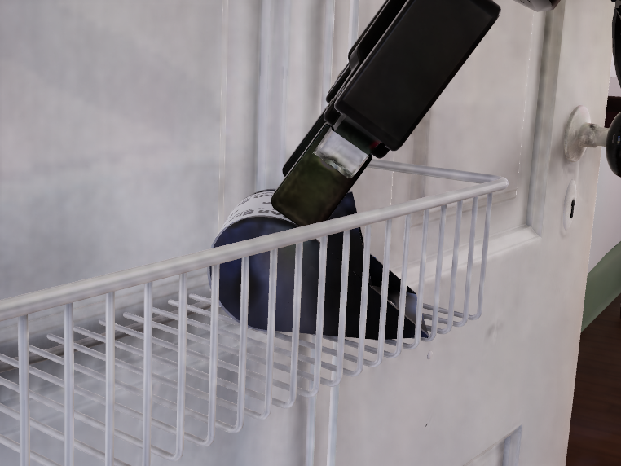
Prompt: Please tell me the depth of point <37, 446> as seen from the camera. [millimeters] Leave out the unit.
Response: 380

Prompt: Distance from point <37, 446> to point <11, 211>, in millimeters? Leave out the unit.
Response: 98

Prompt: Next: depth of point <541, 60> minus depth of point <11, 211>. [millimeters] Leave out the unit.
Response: 354

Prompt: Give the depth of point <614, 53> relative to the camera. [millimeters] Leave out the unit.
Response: 521

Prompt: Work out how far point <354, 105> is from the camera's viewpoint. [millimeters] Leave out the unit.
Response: 316

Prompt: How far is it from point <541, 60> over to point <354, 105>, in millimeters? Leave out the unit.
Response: 434

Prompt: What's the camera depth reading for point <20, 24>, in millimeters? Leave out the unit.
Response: 344

